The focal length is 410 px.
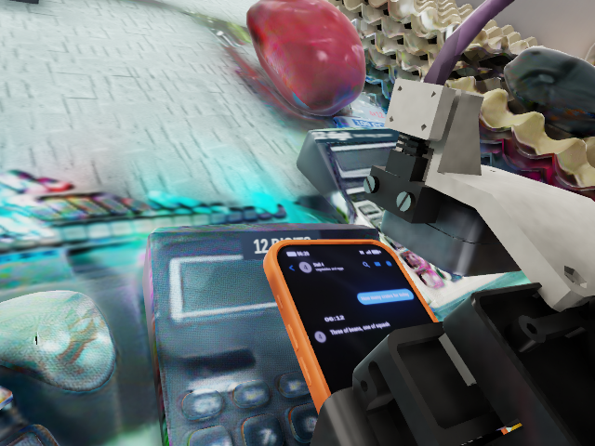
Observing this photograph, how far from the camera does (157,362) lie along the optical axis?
191mm

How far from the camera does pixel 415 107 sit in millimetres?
119

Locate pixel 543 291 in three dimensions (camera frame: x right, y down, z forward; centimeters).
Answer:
(5.5, 1.5, 9.1)

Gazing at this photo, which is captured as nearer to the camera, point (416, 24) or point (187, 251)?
point (187, 251)

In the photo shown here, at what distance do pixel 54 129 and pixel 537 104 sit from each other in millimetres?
446

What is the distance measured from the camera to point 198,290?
214mm

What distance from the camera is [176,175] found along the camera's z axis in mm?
323

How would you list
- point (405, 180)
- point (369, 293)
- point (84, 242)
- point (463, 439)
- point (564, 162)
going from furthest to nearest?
point (564, 162), point (84, 242), point (369, 293), point (405, 180), point (463, 439)

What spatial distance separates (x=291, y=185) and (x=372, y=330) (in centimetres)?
20.9

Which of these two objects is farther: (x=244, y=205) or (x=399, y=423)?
(x=244, y=205)

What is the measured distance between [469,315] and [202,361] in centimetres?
15.1

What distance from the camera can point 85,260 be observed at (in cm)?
23.7

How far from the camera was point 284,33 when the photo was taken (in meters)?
0.44

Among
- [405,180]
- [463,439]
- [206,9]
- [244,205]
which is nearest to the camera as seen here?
[463,439]

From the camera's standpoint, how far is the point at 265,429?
18.1cm

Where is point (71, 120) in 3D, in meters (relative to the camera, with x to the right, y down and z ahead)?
(-0.184, -0.084, 0.333)

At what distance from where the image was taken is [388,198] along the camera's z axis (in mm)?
136

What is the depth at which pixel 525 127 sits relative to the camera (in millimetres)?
412

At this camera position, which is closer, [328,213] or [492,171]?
[492,171]

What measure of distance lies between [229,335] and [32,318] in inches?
3.68

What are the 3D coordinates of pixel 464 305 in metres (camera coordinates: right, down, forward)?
(0.033, 0.016, 0.080)

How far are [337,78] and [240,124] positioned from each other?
0.377 feet

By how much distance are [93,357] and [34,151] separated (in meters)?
0.18
